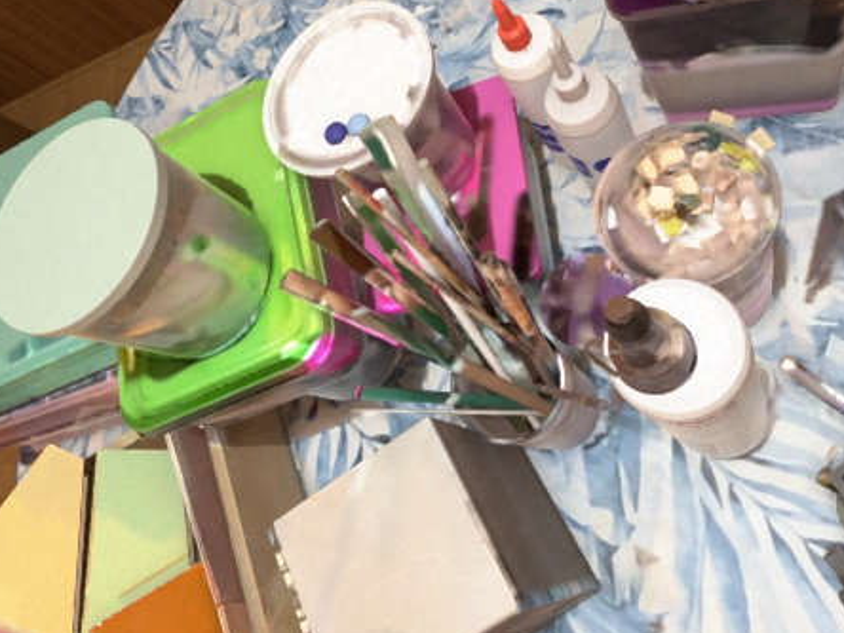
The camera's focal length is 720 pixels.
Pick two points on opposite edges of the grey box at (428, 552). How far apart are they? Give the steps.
Physical size ~ 16.7 cm
Endpoints: (300, 624), (545, 487)
Size in the image = sqrt((545 - 300)**2 + (624 - 487)**2) = 281 px
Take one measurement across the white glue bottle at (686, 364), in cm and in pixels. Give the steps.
Physical size ~ 5.6 cm
Endpoints: (647, 416), (733, 303)
Size in the image = sqrt((733 - 647)**2 + (416 - 303)**2) = 142 px
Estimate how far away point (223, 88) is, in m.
0.74
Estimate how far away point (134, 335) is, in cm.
35.4
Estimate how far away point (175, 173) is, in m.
0.35
